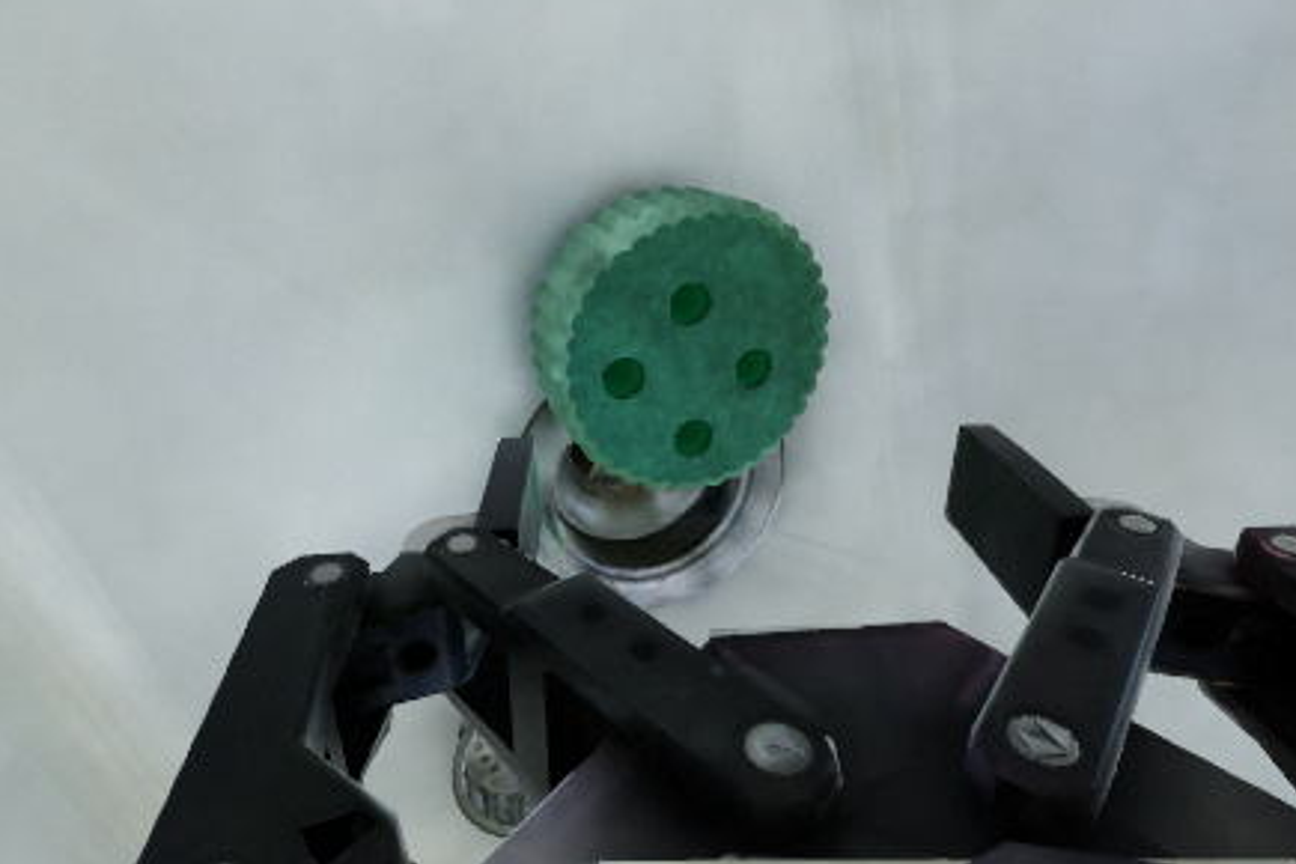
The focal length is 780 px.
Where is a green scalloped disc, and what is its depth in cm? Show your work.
Pixel: (668, 394)
Opposite edges: (659, 488), (696, 188)
Apparent size = sqrt((696 - 659)^2 + (488 - 188)^2) = 302 px
Actual size ≈ 9.8 cm
Depth = focal length * actual size / apparent size = 780 * 9.8 / 302 = 25.3 cm
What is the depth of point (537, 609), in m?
0.094
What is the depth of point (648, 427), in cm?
25.4
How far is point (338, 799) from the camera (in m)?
0.074
